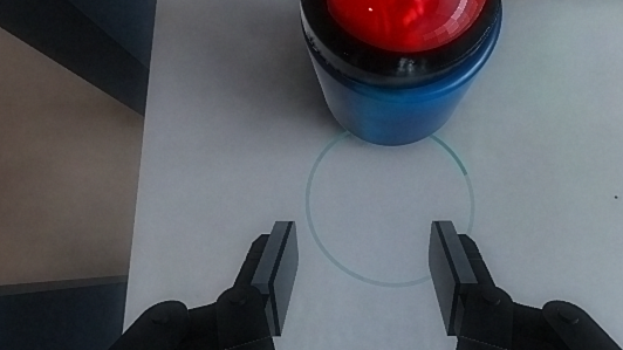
After going 3 cm forward, am I still short of the button at column 368, row 13? Answer yes or no.
Answer: Yes.
In the direction the fingers point, how far is the point at column 430, row 306 ahead of the jaws?
Answer: Around 7.2 cm.
Test item: indicate whether the point at column 430, row 306 is located left or right of the gripper.
Answer: Right.
With a tolerance of 2.5 cm, is the gripper pointed at the point at column 367, row 227? Answer yes or no.
Answer: No.
Would a 20 cm advance of the TCP along its approach vector fall short of the point at column 367, row 227? Answer yes or no.
Answer: No.
How should I move — left/right, up/down — so the gripper aims at the button at column 368, row 13?
Answer: Right by 0.2 cm, up by 7.8 cm.
